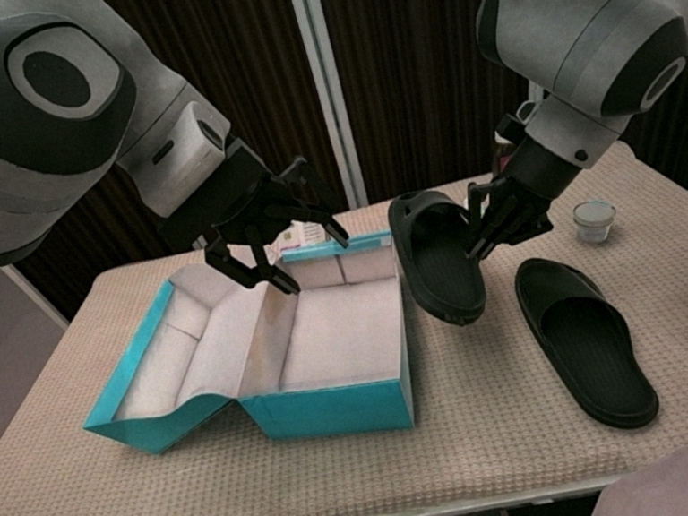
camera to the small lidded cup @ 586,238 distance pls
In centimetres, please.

73.6

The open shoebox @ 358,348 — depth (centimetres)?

68.6

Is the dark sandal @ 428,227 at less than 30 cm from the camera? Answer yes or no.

no

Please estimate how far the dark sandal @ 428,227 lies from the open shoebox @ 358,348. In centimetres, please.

22.7

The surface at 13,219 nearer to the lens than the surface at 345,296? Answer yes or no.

yes

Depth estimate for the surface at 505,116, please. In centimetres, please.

54.7

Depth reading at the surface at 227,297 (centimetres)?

84.0

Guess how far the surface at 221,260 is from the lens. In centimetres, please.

40.5

